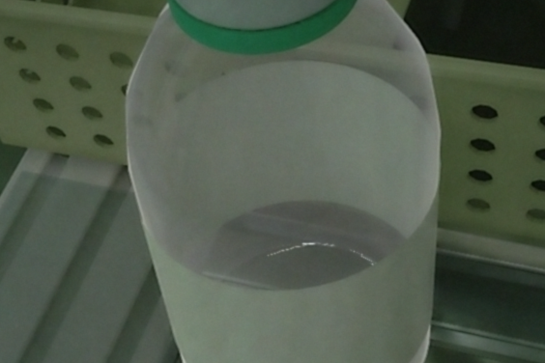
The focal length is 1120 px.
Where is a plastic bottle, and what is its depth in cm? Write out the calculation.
Pixel: (327, 241)
Edge pixels: (137, 205), (437, 205)
Apparent size = 437 - 137 = 300 px
True size ≈ 7.7 cm
Distance = focal length · true size / apparent size = 1120 · 7.7 / 300 = 28.7 cm
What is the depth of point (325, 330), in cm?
29.8
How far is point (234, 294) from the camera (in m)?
0.29
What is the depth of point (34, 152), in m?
0.44
